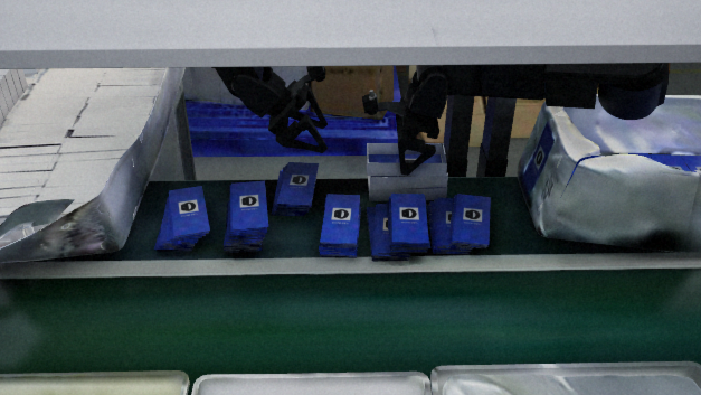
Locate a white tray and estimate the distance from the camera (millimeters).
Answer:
(382, 147), 1289 millimeters

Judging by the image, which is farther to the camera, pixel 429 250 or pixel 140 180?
pixel 140 180

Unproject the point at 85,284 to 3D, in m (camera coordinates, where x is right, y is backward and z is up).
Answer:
(-0.425, -1.095, -0.140)

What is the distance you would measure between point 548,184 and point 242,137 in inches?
66.31

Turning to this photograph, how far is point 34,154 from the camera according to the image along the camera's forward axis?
4.128ft

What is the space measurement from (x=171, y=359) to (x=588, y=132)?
0.91 meters

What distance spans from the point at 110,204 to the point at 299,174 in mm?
351

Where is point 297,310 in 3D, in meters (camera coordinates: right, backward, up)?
(-0.081, -1.049, -0.173)

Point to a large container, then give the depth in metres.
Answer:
[76, 228], 1.113 metres

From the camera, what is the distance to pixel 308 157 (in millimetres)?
2729

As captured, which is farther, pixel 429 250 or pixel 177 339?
pixel 429 250

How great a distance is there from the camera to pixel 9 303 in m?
1.06

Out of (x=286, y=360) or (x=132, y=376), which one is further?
(x=286, y=360)

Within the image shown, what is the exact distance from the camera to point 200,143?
2.69 meters

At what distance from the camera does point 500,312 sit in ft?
3.43

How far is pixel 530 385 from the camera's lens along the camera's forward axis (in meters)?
0.84

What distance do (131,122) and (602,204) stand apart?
894 mm

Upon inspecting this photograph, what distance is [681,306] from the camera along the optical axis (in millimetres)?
1059

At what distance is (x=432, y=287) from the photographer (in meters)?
1.09
